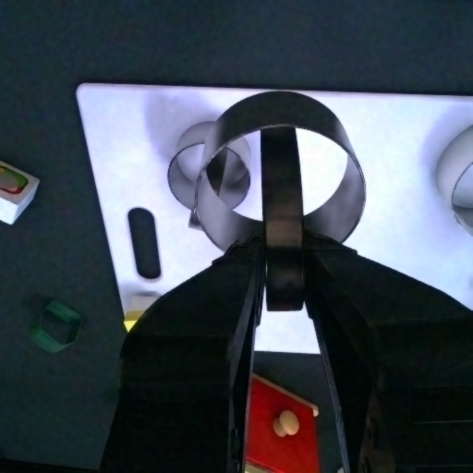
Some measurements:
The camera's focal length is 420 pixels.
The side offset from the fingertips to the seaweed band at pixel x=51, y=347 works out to 19.7 centimetres to the left.
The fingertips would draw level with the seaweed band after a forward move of 14.2 centimetres.
